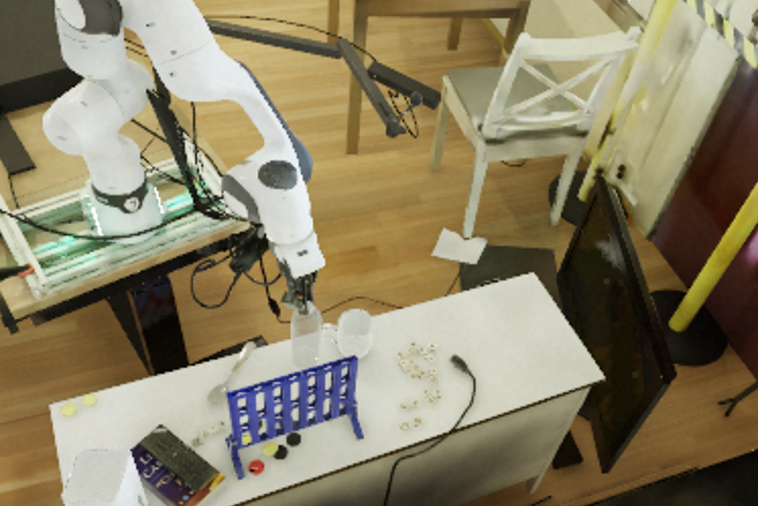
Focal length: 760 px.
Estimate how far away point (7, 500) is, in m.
2.103
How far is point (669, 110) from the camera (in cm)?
277.9
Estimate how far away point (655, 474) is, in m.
2.374
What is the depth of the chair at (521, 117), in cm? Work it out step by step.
Actual size ≈ 57.2 cm
Edges: (443, 82), (583, 146)
Size in the image = √((583 - 443)² + (146 - 82)²) = 154 px
Depth = focal length × actual size / size in the image = 760 × 57.2 / 154 = 282.3 cm
